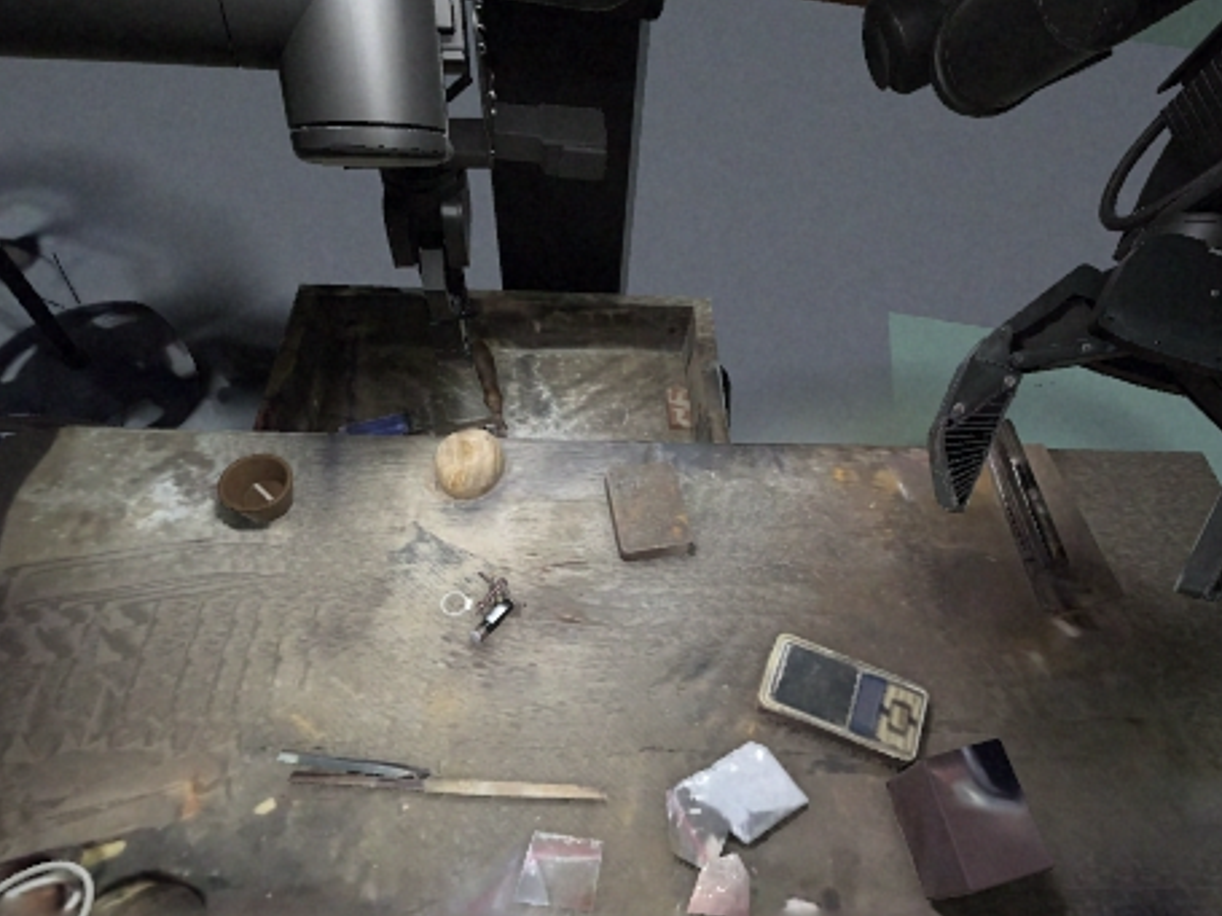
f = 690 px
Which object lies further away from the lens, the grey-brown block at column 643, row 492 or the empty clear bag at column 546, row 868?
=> the grey-brown block
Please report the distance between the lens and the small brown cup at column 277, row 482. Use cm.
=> 59.1 cm
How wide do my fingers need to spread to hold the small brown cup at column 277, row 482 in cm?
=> 6.0 cm
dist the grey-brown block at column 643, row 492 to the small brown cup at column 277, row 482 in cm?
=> 31.2 cm
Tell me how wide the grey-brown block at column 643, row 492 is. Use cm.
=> 6.3 cm
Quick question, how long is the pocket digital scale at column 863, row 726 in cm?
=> 11.9 cm
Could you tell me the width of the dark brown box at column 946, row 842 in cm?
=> 8.3 cm
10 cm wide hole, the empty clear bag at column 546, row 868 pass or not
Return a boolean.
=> true
